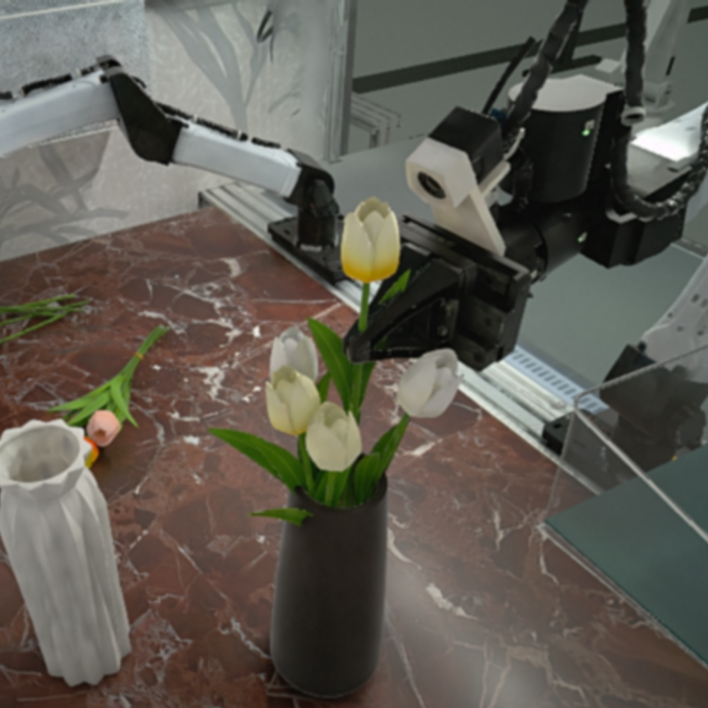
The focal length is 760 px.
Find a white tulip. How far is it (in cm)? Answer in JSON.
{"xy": [426, 377], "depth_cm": 45.2}
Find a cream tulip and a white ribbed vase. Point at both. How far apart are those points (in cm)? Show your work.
Cream tulip: at (359, 255), depth ≈ 40.5 cm
White ribbed vase: at (75, 523), depth ≈ 54.7 cm
Gap in the image plane ≈ 24.5 cm
Depth gap = 54.7 - 40.5 = 14.2 cm
Total distance = √(gap in the image plane² + depth gap²) = √(24.5² + 14.2²) = 28.3 cm
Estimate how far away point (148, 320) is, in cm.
110.6
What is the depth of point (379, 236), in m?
0.40
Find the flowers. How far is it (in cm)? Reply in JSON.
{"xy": [98, 408], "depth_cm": 86.8}
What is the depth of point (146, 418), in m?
0.94
